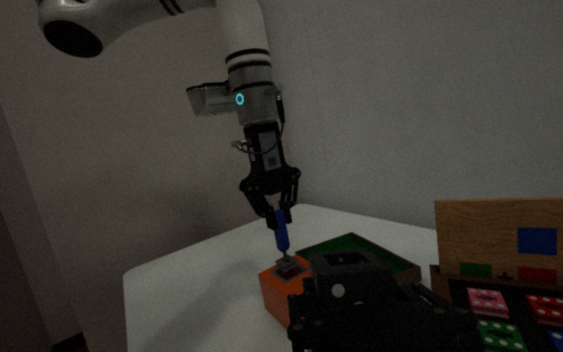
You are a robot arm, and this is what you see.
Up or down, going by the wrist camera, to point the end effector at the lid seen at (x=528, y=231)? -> Up
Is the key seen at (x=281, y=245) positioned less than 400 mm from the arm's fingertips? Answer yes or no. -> Yes
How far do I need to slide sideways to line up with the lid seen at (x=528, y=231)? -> Right by 179 mm
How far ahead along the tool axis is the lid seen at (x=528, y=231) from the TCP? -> 35 mm
